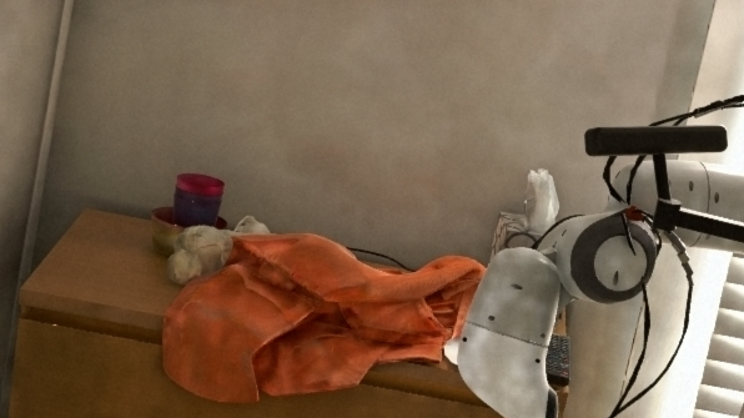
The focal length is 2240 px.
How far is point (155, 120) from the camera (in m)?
3.605
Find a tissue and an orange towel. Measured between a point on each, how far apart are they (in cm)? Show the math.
Tissue: at (542, 195), depth: about 347.7 cm
Orange towel: at (291, 302), depth: about 315.9 cm
Offset across the image: about 40.3 cm
Depth offset = 347.7 - 315.9 = 31.8 cm
Straight-line distance = sqrt(offset across the image^2 + depth offset^2) = sqrt(40.3^2 + 31.8^2) = 51.3 cm
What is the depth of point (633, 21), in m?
3.505
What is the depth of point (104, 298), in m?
3.184
